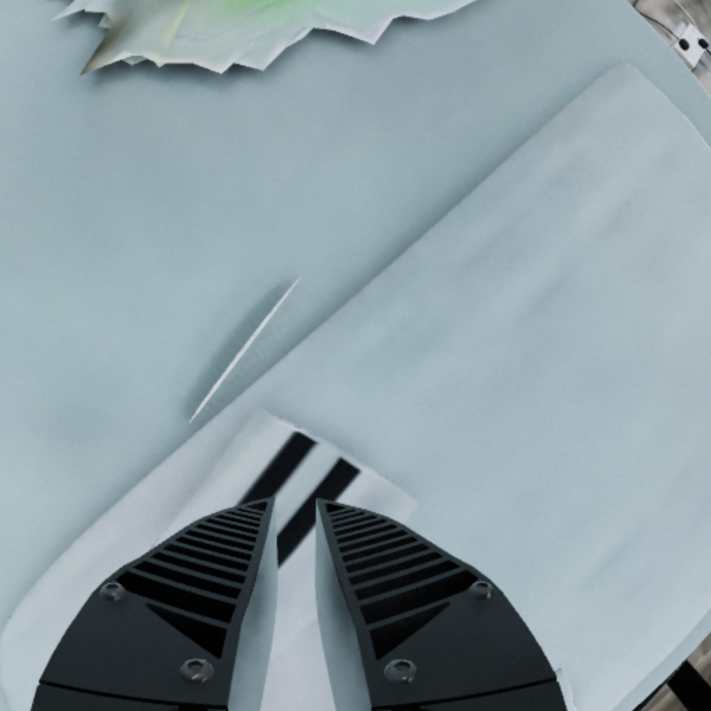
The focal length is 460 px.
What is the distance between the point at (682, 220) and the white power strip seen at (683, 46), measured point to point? 62.1 in.
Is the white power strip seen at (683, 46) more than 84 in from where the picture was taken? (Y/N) N.
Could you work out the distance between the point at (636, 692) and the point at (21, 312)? 14.4 in.
